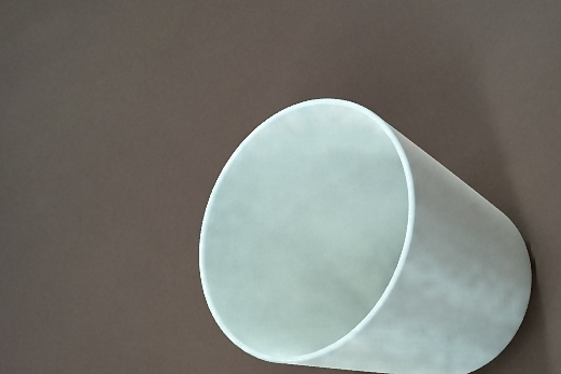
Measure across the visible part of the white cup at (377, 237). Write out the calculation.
Physical span: about 9.9 cm
Opposite edges: (203, 220), (527, 252)
Span in the image = sqrt((527 - 203)^2 + (252 - 220)^2) = 326 px
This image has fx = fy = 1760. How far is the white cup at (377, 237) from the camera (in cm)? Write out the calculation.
Distance from the camera = focal length * physical span / span in the image = 1760 * 9.9 / 326 = 53.4 cm
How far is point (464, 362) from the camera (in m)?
0.534
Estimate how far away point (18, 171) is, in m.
0.710
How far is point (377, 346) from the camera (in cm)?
49.2
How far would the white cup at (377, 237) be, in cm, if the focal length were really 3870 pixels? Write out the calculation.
Distance from the camera = focal length * physical span / span in the image = 3870 * 9.9 / 326 = 117.5 cm
